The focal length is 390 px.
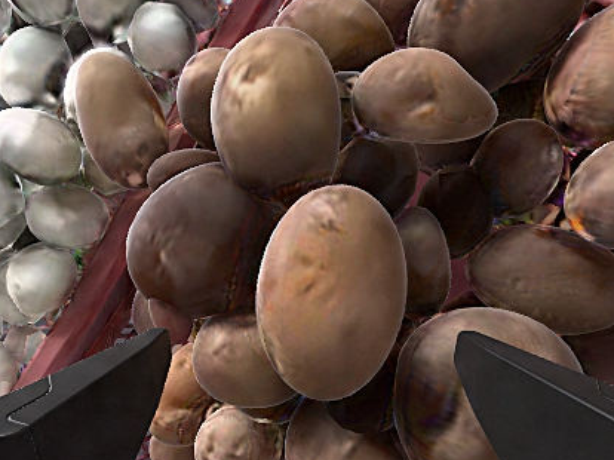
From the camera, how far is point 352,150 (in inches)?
7.63

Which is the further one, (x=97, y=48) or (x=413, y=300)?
(x=97, y=48)

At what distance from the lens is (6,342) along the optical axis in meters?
0.297

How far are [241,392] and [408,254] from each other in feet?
0.333

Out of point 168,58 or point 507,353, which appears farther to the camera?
point 168,58

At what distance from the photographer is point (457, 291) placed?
0.964ft

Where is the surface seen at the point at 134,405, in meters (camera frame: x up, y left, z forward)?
(-0.039, 0.038, 0.081)

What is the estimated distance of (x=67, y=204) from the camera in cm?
25.2

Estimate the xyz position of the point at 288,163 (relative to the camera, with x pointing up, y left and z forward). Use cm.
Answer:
(2.7, 0.8, 17.0)

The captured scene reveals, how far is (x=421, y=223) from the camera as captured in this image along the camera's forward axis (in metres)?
0.191

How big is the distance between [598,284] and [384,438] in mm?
113

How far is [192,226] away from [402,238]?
98mm

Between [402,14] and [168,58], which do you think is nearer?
[402,14]

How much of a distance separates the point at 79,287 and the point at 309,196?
20.8cm

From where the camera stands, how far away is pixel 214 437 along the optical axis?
0.219m

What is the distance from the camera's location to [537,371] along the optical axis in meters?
0.078

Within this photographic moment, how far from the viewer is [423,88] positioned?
0.556ft
